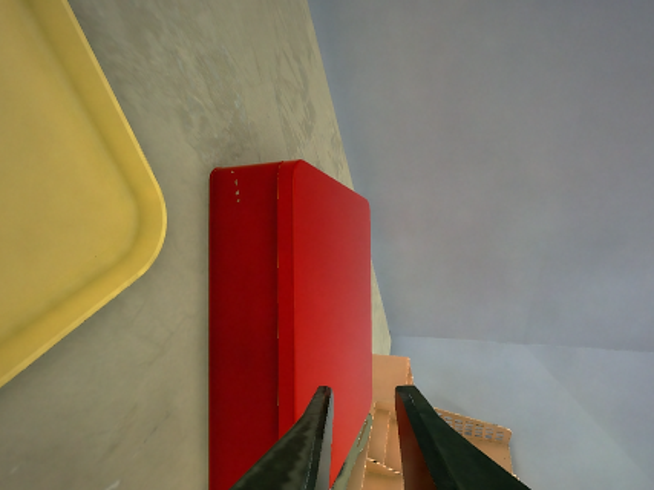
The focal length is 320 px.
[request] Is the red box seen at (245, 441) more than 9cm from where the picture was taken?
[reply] yes
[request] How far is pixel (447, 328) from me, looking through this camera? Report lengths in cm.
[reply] 84.9cm
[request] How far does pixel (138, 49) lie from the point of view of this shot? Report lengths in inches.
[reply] 7.1in
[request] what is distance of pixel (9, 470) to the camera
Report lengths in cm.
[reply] 12.8cm
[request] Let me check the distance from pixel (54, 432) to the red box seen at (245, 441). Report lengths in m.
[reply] 0.106m
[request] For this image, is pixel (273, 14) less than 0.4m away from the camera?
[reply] yes
